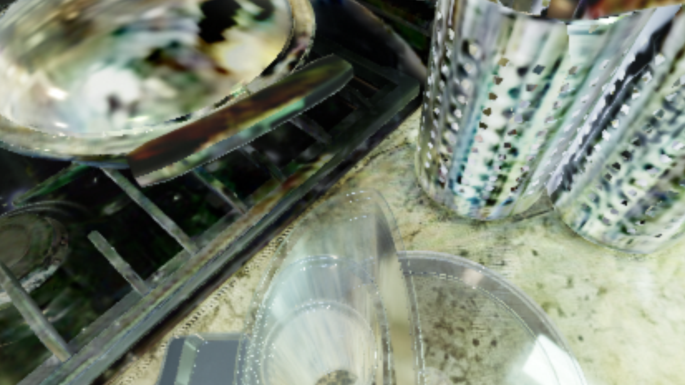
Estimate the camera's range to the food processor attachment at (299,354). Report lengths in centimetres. 17.1
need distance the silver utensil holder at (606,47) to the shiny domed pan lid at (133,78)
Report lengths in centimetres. 28.2
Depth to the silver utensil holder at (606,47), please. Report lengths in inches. 7.6
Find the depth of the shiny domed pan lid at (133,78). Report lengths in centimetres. 27.1
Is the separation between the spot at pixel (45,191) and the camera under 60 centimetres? Yep
